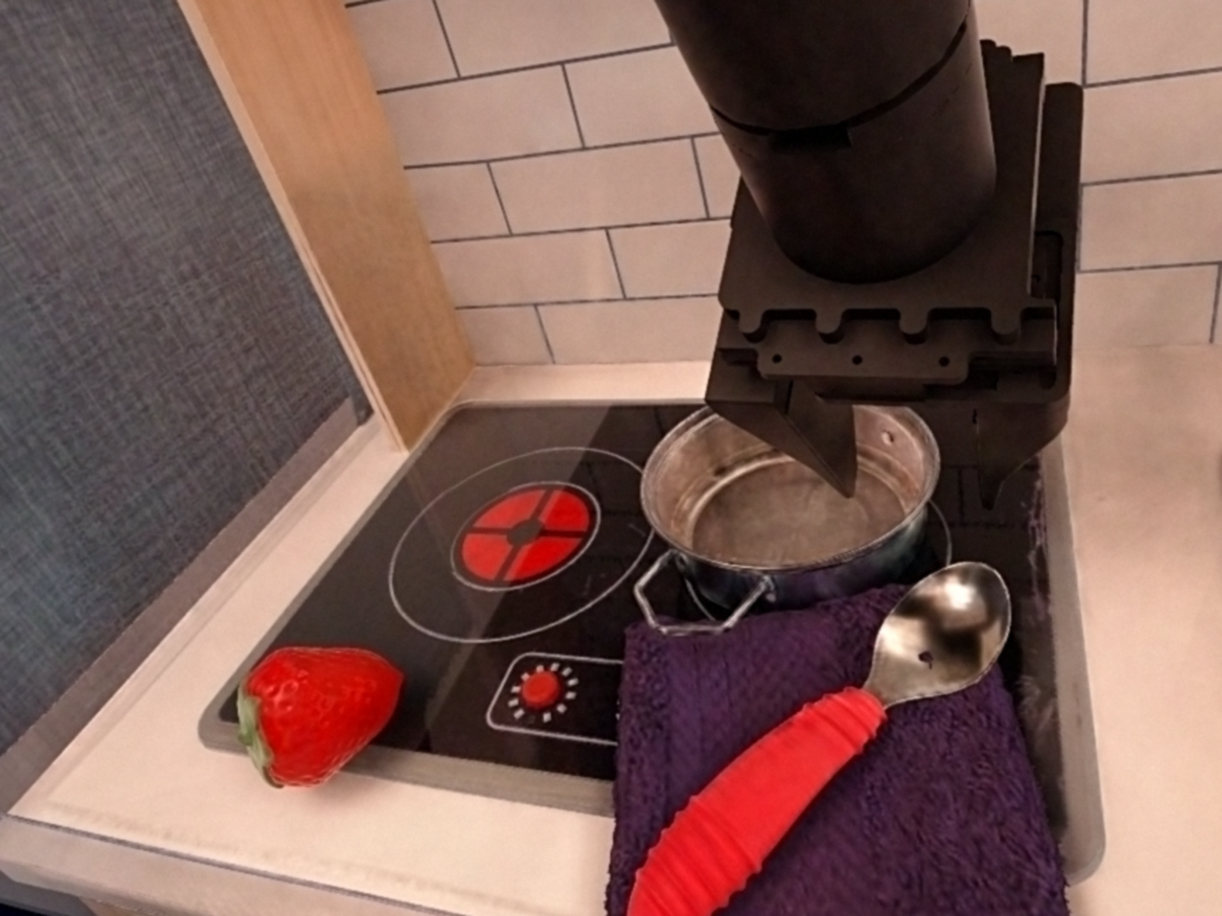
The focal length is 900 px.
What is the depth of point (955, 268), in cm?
20.8
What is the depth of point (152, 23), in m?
0.442
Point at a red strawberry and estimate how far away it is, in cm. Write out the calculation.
Location: (320, 710)
Edges: (268, 656), (356, 753)
Span in pixels = √((356 − 268)² + (753 − 656)²) = 131 px
Physical span ≈ 3.8 cm
Distance from the camera = focal length × physical span ÷ span in pixels = 900 × 3.8 ÷ 131 = 26.1 cm
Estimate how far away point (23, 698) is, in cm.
37.8
